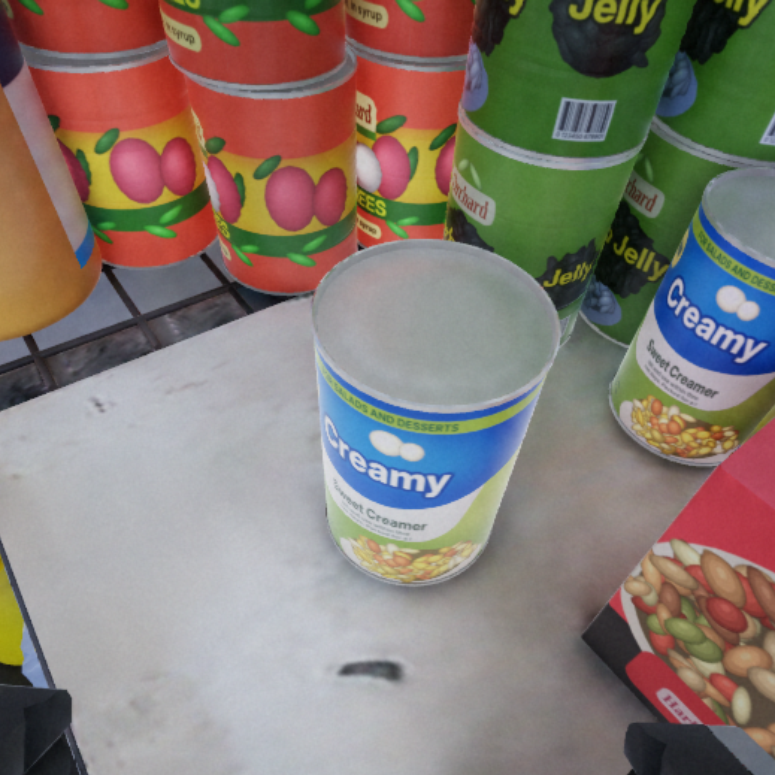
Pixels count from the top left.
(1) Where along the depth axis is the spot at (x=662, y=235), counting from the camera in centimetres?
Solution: 29.1 cm
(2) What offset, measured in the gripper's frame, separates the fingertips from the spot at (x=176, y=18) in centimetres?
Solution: Left 8.5 cm / up 21.0 cm / forward 18.5 cm
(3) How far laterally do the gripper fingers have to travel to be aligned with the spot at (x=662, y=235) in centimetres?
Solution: Right 13.7 cm
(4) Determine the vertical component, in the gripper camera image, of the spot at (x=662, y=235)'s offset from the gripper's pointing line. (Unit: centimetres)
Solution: Up 12.7 cm
